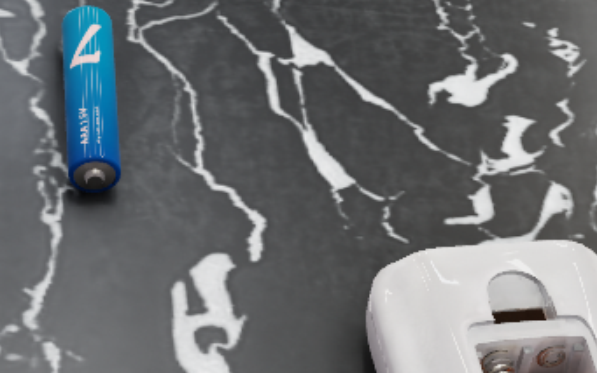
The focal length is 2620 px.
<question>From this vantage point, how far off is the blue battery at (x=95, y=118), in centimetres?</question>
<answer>51.6 centimeters</answer>
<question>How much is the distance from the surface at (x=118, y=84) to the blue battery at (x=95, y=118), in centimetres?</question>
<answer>2.3 centimeters</answer>
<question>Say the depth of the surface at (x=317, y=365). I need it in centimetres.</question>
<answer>49.6 centimeters</answer>
